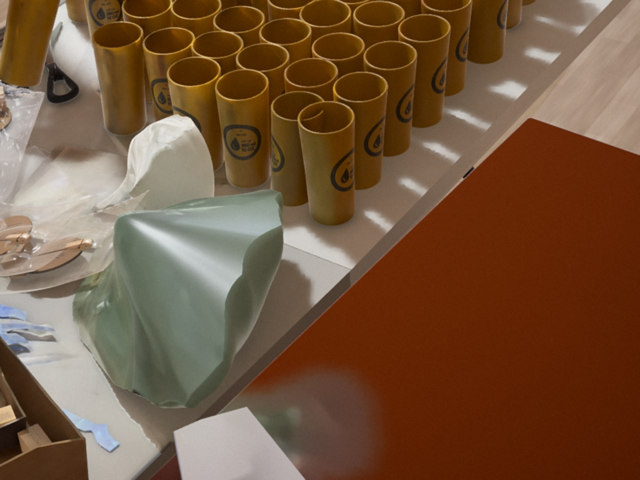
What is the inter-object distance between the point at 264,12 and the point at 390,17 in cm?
18.0

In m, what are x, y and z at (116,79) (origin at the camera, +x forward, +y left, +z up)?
(2.258, 0.259, 0.205)

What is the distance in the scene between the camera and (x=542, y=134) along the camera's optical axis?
84.93 inches

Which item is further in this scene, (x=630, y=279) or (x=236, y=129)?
(x=236, y=129)

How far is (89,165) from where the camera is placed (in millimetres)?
2259

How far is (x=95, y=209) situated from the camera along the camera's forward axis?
7.125 feet

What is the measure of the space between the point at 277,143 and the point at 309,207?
89 mm

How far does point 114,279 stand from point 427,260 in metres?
0.353

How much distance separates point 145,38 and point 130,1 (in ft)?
0.346

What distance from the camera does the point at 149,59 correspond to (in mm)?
2226

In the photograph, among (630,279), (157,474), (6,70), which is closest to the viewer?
(157,474)

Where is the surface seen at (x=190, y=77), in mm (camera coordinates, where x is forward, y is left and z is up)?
(2214, 161, 202)

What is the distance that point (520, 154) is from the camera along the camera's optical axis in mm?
2129

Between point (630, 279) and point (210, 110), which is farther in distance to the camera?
point (210, 110)

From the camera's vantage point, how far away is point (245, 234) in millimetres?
1954

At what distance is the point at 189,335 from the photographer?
186.8 cm

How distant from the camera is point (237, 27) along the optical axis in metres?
2.310
